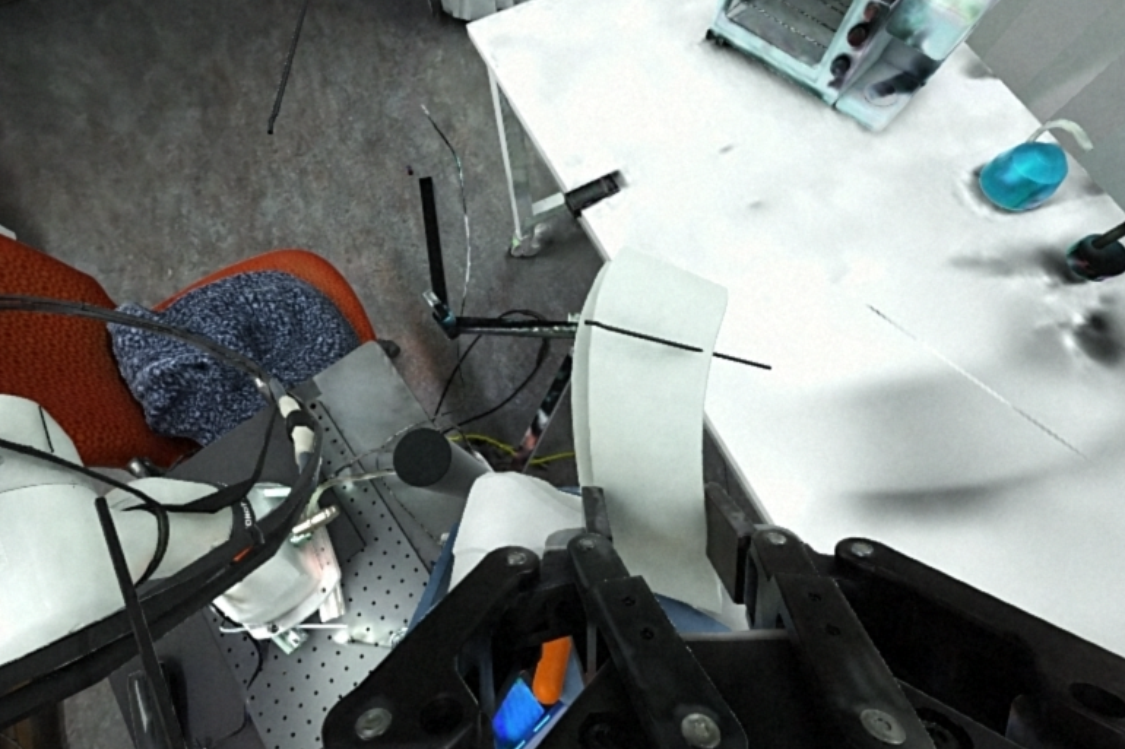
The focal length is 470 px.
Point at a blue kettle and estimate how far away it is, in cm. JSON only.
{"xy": [1024, 167], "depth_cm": 81.3}
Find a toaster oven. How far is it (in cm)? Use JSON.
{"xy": [830, 37], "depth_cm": 92.8}
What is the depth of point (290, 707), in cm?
66.4
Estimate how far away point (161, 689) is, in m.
0.067
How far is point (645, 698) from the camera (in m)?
0.069
